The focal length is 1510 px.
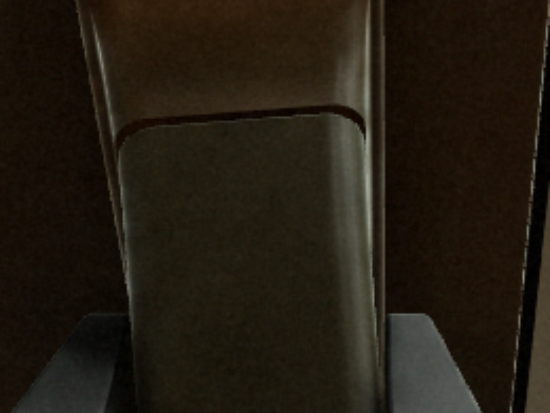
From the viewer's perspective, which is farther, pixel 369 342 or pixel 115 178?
pixel 115 178

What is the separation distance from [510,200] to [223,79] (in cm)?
6.7

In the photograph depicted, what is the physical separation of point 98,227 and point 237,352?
0.227 ft

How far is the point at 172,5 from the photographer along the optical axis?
140mm

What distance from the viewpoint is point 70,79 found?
176 millimetres

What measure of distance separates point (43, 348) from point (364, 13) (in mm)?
87

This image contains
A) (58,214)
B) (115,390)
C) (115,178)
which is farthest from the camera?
(58,214)

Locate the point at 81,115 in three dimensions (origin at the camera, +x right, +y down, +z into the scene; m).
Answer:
(-0.023, -0.011, 0.180)

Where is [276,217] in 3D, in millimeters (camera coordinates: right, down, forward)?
(0, 1, 133)

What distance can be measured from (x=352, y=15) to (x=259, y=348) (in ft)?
0.11

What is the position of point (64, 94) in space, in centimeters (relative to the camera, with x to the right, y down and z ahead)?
(-2.5, -1.3, 17.7)

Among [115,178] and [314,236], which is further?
[115,178]

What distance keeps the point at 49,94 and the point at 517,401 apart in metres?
0.10

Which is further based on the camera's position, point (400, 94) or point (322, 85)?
point (400, 94)

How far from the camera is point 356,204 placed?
0.14 meters

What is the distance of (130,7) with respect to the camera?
0.461 ft

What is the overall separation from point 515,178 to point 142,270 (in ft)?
0.24

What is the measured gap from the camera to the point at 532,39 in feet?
0.57

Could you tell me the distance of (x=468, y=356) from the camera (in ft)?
0.71

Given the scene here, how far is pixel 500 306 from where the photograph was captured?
210 millimetres

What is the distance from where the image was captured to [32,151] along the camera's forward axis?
0.18 meters

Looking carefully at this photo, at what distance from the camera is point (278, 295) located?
0.13 metres

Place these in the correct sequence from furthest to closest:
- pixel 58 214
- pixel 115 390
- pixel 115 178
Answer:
pixel 58 214, pixel 115 178, pixel 115 390
